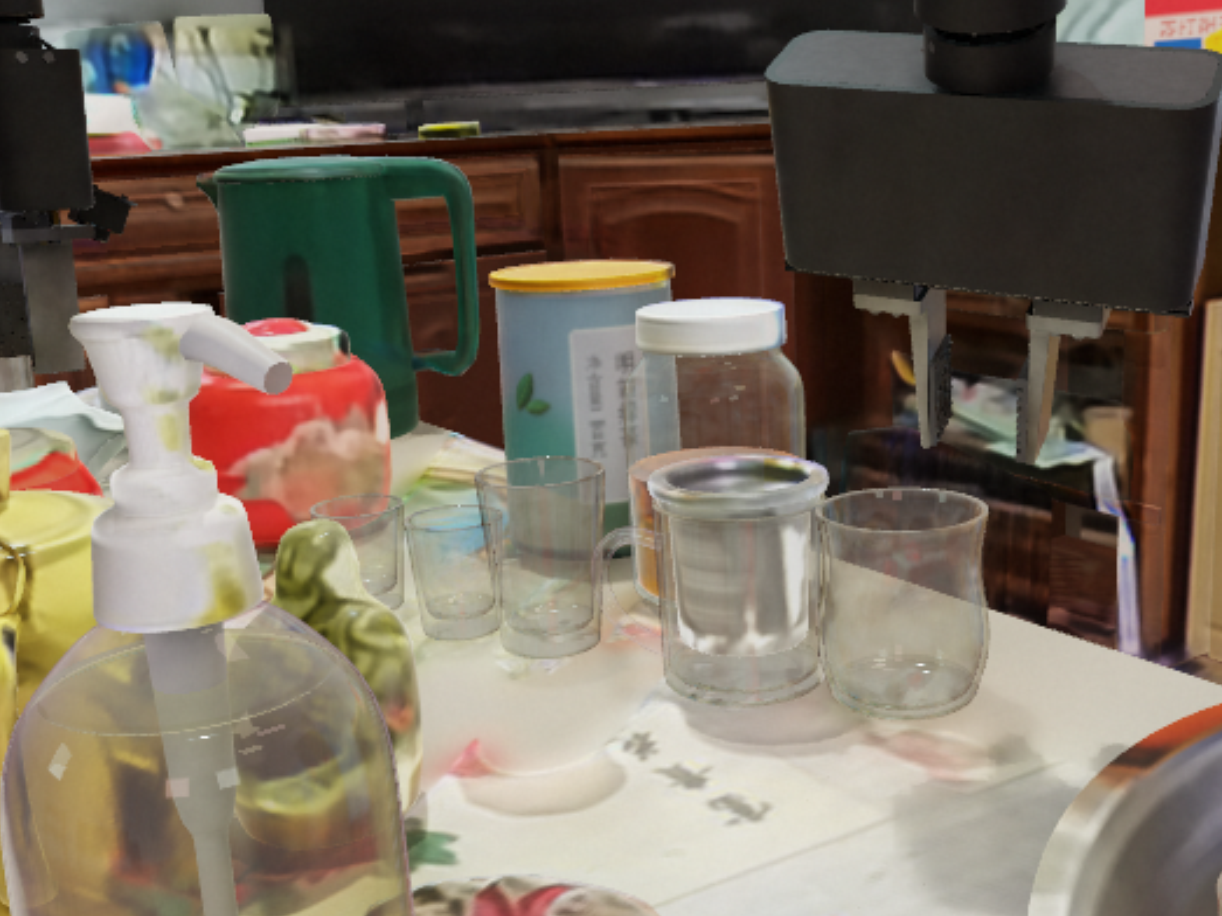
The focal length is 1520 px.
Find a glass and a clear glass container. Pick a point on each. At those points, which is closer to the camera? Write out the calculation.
Glass: at (529, 550), depth ≈ 67.9 cm
Clear glass container: at (910, 625), depth ≈ 59.1 cm
Compare the depths: 59.1 < 67.9
Closer to the camera: clear glass container
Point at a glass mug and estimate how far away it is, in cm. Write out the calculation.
Pixel: (755, 653)
Edge pixels: (708, 519), (713, 705)
Apparent size = √((713 - 708)² + (705 - 519)²) = 186 px
Physical size ≈ 8.0 cm
Depth = focal length × physical size / apparent size = 1520 × 8.0 / 186 = 65.4 cm
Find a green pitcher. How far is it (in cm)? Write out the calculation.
Pixel: (290, 211)
Edge pixels: (224, 304), (478, 290)
Apparent size = √((478 - 224)² + (304 - 290)²) = 254 px
Physical size ≈ 19.4 cm
Depth = focal length × physical size / apparent size = 1520 × 19.4 / 254 = 116.1 cm
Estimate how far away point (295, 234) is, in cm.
112.9
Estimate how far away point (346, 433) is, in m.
0.91
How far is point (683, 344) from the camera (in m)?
0.72
